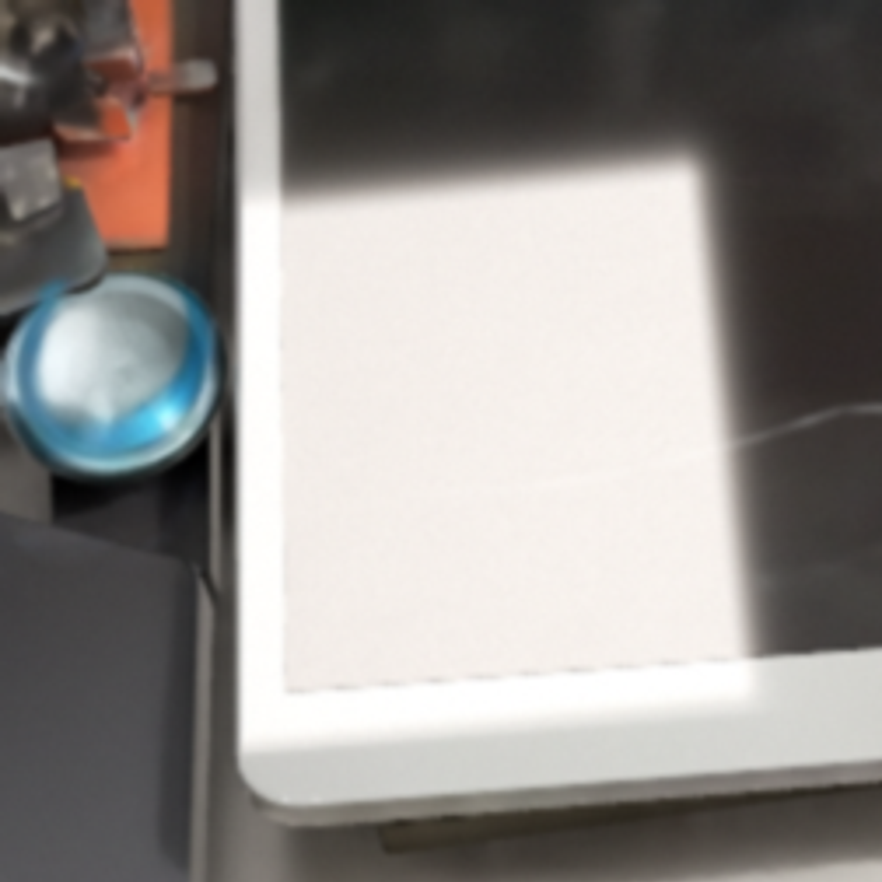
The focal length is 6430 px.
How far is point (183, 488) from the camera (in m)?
0.99
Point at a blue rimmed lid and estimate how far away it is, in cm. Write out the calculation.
Location: (155, 344)
Edge pixels: (10, 431), (219, 326)
Apparent size = sqrt((219 - 10)^2 + (431 - 326)^2) = 234 px
True size ≈ 3.7 cm
Distance from the camera = focal length * true size / apparent size = 6430 * 3.7 / 234 = 101.7 cm
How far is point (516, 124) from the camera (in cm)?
100.1
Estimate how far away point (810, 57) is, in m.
1.00
